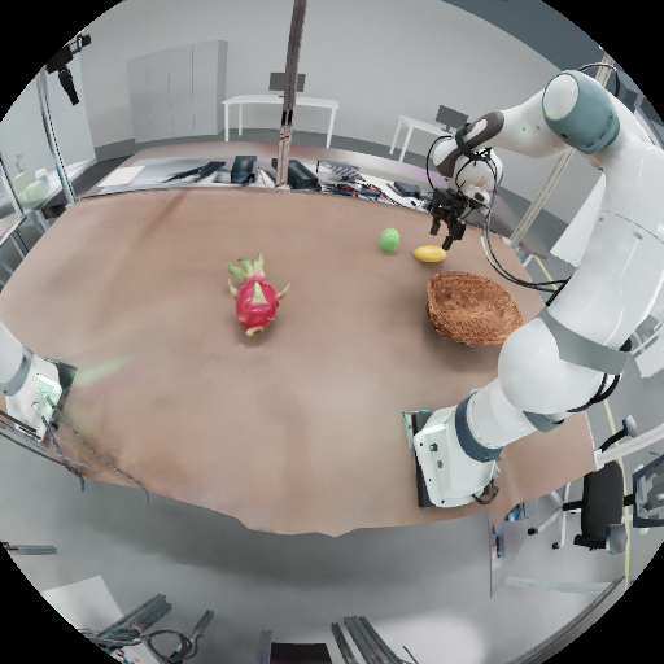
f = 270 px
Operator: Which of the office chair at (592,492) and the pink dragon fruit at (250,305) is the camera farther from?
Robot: office chair
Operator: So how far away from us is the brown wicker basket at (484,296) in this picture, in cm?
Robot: 77.1
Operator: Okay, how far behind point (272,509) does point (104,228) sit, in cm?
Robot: 35.6
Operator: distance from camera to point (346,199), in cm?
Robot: 106.4
